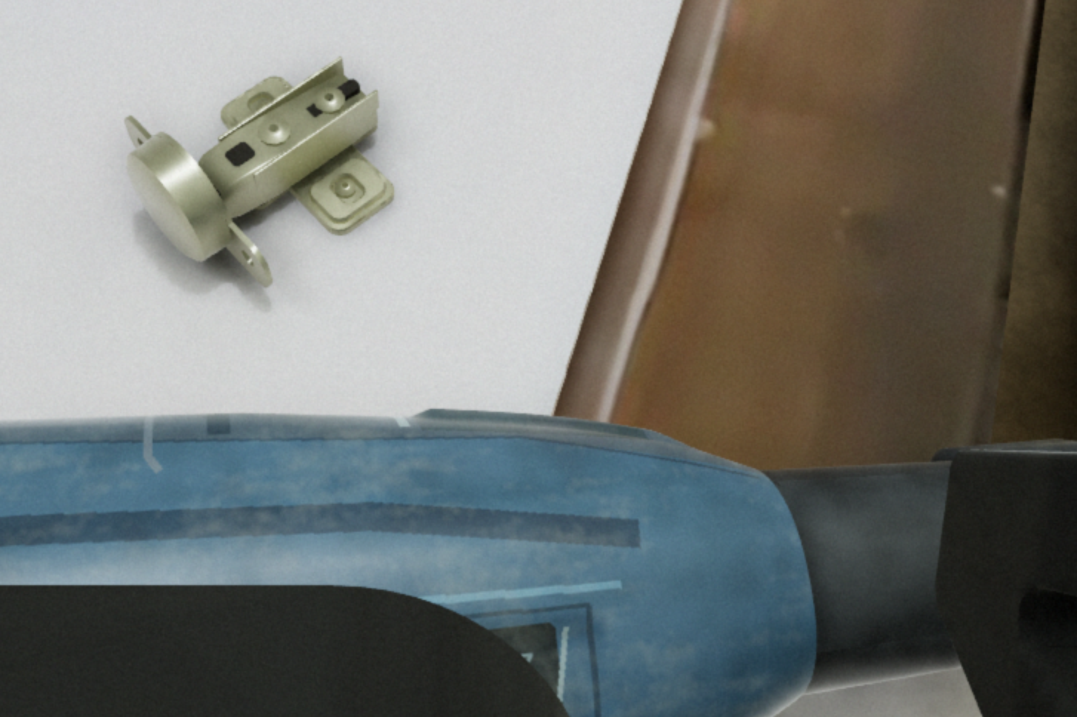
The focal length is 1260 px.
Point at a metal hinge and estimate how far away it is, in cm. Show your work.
Location: (319, 138)
Edge pixels: (149, 215), (362, 155)
Size in the image = sqrt((362 - 149)**2 + (215 - 155)**2) = 221 px
True size ~ 5.9 cm
Distance from the camera = focal length * true size / size in the image = 1260 * 5.9 / 221 = 33.6 cm
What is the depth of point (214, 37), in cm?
35.8
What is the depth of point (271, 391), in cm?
30.6
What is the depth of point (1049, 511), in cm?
9.0
